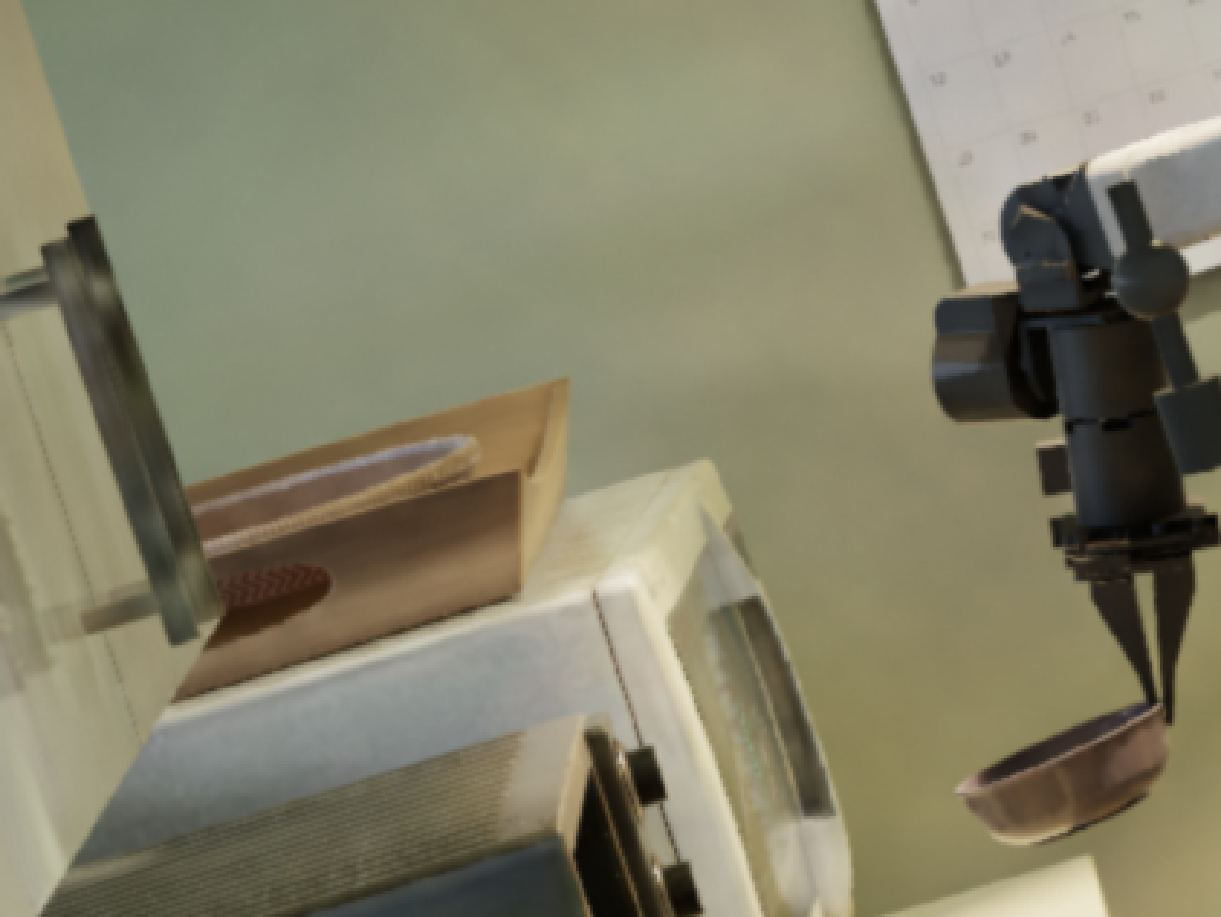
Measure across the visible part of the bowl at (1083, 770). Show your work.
Real size ≈ 10.4 cm
Edge pixels: (981, 821), (1168, 738)
Size in pixels = √((1168 - 981)² + (821 - 738)²) = 205 px
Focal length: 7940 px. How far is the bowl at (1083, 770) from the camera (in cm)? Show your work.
Depth = focal length × real size / size in pixels = 7940 × 10.4 / 205 = 402.8 cm
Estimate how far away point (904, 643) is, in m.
4.72
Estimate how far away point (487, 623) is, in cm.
407.5
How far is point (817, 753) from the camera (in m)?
4.47
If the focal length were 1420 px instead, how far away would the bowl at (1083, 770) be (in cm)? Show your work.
Depth = focal length × real size / size in pixels = 1420 × 10.4 / 205 = 72.0 cm
